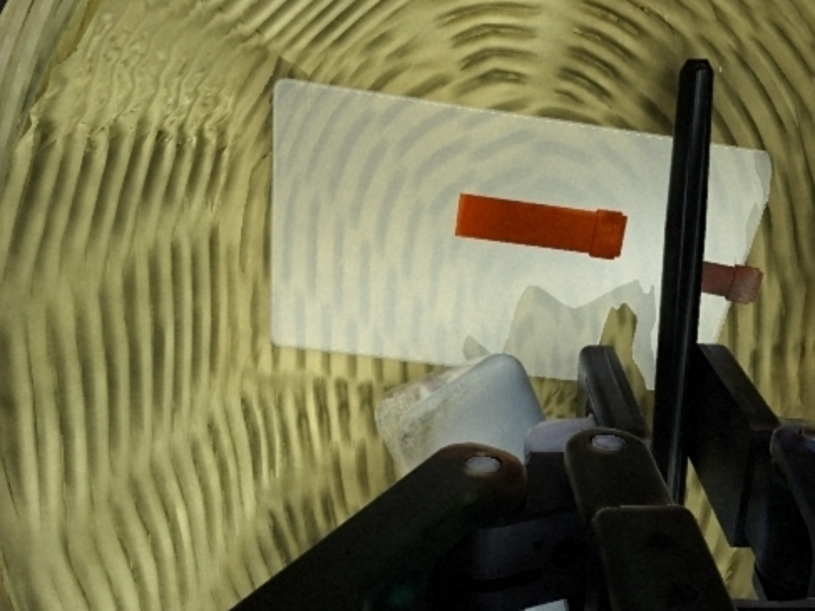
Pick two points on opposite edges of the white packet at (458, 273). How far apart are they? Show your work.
Physical span ≈ 4.9 cm
Edge pixels: (448, 366), (478, 107)
Span in pixels = √((478 − 448)² + (366 − 107)²) = 261 px
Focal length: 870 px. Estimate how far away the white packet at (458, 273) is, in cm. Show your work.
Depth = focal length × physical span / span in pixels = 870 × 4.9 / 261 = 16.3 cm
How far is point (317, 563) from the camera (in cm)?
9.9
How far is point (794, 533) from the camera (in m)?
0.126
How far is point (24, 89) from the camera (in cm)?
10.2
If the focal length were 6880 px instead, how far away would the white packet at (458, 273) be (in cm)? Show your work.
Depth = focal length × physical span / span in pixels = 6880 × 4.9 / 261 = 129.2 cm
